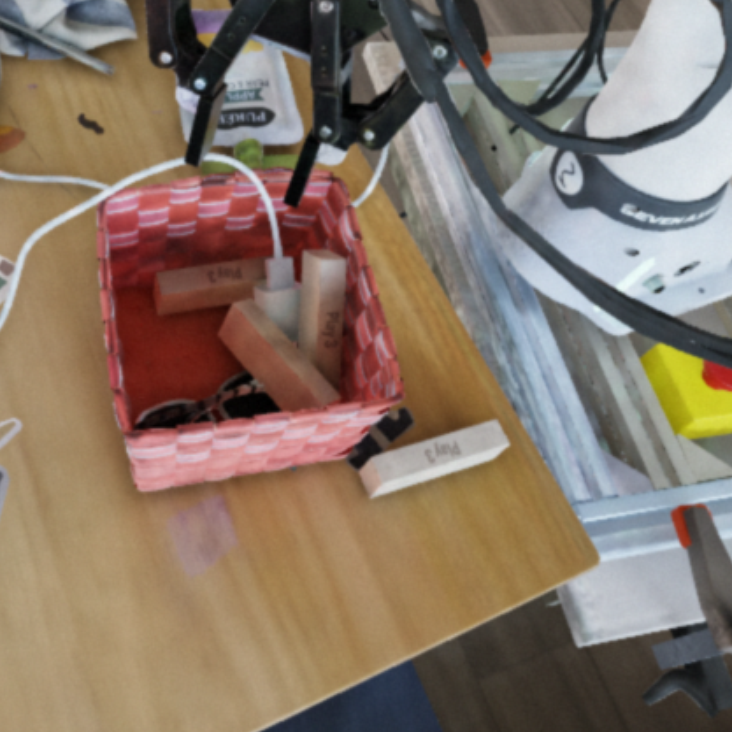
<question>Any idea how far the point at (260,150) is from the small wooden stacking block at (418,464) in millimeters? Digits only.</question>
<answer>214</answer>
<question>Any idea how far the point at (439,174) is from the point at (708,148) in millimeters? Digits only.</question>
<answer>299</answer>
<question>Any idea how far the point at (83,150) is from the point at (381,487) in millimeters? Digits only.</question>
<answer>270</answer>
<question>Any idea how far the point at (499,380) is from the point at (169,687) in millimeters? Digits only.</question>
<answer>455</answer>
